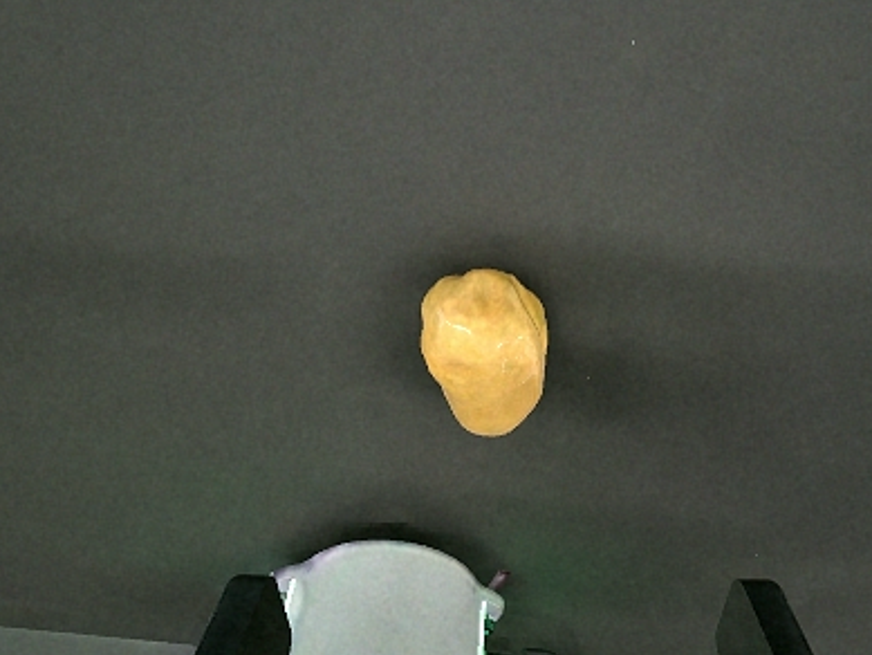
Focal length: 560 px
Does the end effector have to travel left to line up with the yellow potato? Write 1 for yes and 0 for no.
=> 1
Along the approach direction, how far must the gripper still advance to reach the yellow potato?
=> 14.2 centimeters
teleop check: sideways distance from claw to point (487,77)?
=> 0.8 centimeters to the left
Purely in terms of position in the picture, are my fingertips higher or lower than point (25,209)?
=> Lower
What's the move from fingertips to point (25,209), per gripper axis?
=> 23.9 centimeters to the left, 1.6 centimeters up and 19.4 centimeters forward
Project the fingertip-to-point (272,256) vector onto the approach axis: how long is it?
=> 19.8 centimeters
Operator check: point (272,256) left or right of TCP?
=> Left
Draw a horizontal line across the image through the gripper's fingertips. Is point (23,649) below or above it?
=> Below
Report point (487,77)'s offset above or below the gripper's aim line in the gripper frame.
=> 7.7 centimeters up
